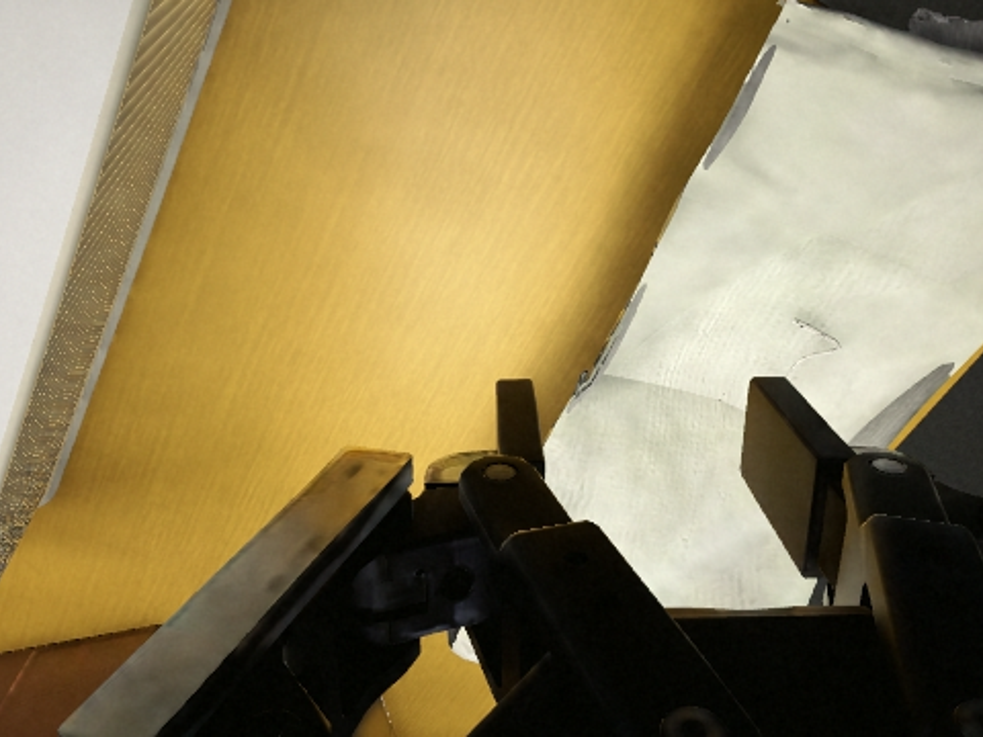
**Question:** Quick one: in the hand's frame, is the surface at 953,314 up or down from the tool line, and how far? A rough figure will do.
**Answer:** 5 centimetres down.

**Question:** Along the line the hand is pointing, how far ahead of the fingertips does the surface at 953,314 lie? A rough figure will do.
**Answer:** About 22 centimetres.

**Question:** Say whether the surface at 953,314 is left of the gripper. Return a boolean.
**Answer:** False

